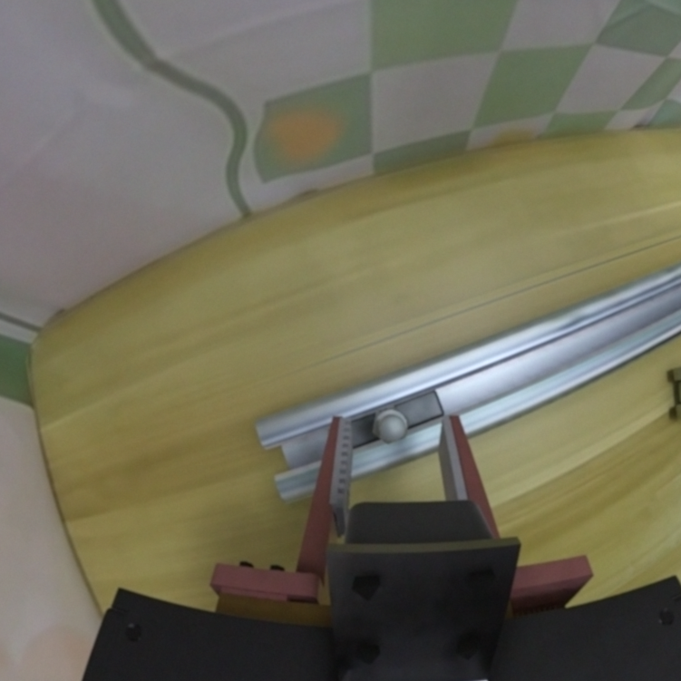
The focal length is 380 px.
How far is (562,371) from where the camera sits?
19.7 cm

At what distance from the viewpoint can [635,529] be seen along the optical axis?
20.3cm

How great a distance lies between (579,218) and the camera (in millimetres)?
252

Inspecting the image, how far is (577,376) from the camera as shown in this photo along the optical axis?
7.65 inches

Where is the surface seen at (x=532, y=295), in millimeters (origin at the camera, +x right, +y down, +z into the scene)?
(138, -34, 245)

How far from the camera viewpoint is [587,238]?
24.8 centimetres

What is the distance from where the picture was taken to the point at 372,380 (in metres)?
0.210

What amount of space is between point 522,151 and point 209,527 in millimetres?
390

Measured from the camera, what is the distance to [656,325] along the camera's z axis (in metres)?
0.193

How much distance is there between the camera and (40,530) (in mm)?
221

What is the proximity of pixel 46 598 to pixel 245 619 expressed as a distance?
11.75 inches

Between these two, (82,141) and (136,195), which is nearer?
(82,141)

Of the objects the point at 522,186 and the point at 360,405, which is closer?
the point at 360,405

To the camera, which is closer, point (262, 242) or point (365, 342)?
point (365, 342)

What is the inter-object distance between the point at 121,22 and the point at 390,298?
0.746ft

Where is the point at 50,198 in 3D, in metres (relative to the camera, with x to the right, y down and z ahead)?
(-0.182, -0.088, 0.174)

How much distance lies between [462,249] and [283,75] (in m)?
0.169

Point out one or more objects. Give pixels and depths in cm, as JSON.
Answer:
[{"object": "silver metal rail", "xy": [471, 374], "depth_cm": 20.4}]
